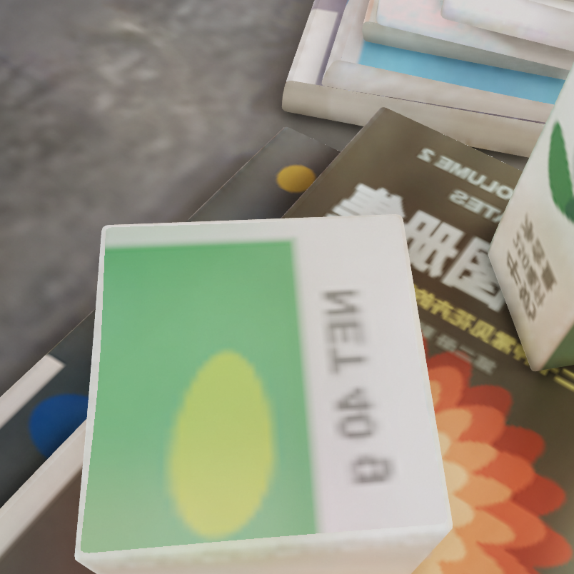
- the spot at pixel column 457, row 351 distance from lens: 9.9 inches
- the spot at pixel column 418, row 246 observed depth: 10.9 inches
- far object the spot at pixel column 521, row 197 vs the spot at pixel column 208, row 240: the spot at pixel column 521, row 197
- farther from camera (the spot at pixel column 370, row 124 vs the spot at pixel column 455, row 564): the spot at pixel column 370, row 124
